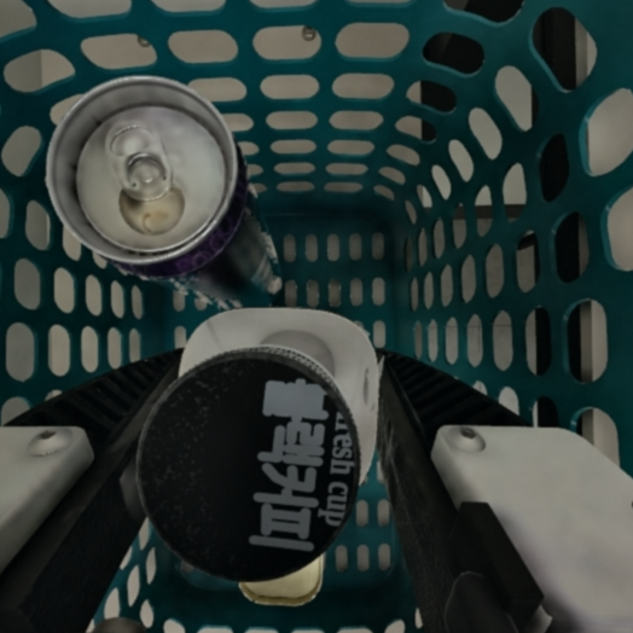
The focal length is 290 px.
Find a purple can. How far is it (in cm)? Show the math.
Position in the image: (114, 179)
Edge pixels: (70, 233), (250, 173)
Size in pixels = √((250 - 70)² + (233 - 173)²) = 190 px
Real size ≈ 5.5 cm
Depth = focal length × real size / size in pixels = 290 × 5.5 / 190 = 8.4 cm
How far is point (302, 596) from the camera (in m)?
0.19
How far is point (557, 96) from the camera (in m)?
0.10
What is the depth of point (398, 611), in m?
0.22
